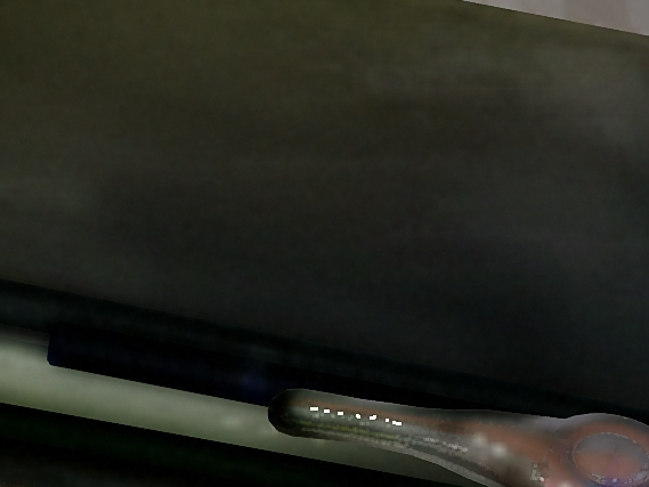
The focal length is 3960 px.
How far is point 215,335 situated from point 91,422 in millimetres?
28

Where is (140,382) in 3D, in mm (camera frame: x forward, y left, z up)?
(669, 31, -23)

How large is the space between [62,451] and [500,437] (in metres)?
0.086

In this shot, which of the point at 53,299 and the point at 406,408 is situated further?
the point at 53,299

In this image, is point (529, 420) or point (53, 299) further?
point (53, 299)

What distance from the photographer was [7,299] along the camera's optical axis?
672 mm

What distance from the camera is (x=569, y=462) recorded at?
603 millimetres

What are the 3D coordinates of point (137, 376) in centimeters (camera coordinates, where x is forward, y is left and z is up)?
(66.7, 3.1, -2.2)

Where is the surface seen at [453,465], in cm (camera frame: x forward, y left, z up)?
(61.0, -2.0, -3.4)

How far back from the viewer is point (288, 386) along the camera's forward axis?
0.665 m

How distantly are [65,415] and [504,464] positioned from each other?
9.0 cm

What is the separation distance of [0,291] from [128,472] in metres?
0.042

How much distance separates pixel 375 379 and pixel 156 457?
0.041 meters

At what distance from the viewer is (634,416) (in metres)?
0.670

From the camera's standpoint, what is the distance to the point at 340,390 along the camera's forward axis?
26.19 inches

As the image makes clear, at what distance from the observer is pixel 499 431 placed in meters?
0.608

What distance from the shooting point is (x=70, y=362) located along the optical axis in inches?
26.26

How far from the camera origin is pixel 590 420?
612 mm

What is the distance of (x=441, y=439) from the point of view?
2.000 ft
